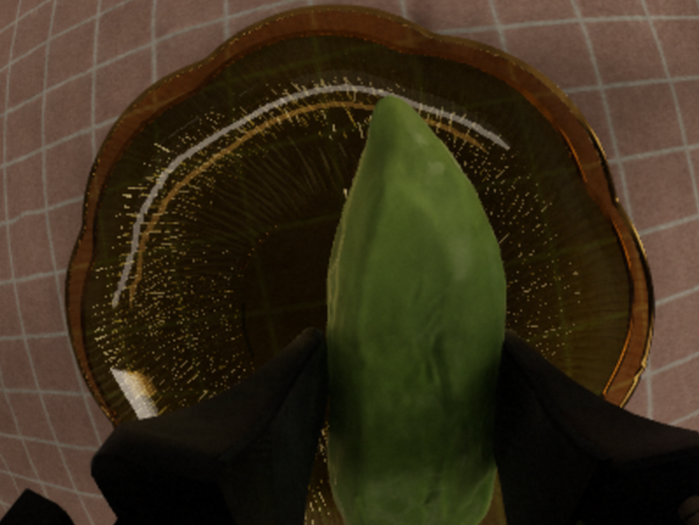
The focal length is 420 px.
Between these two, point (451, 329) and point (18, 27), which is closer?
point (451, 329)

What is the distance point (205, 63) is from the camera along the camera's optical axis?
15.1 centimetres

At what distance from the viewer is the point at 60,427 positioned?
0.778 feet

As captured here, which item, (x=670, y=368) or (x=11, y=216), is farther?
(x=11, y=216)

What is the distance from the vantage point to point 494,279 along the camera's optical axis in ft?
0.316

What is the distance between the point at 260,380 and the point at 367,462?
0.032 meters

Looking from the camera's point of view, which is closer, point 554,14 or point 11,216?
point 554,14

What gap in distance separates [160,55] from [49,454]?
0.287 meters

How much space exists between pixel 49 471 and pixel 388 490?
11.99 inches

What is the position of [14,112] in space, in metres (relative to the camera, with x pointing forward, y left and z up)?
(0.225, 0.245, 0.093)

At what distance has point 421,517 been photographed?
9.4 cm

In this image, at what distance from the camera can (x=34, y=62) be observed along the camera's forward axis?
0.219 m

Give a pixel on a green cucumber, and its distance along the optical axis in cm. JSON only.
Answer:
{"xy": [417, 343], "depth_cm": 9.2}

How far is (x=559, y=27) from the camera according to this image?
17.3 cm

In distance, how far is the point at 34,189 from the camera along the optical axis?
0.224 meters

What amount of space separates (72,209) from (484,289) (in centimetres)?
24.0

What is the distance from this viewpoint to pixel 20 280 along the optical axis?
0.231 meters

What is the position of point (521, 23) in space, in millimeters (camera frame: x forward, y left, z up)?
(177, -85, 120)
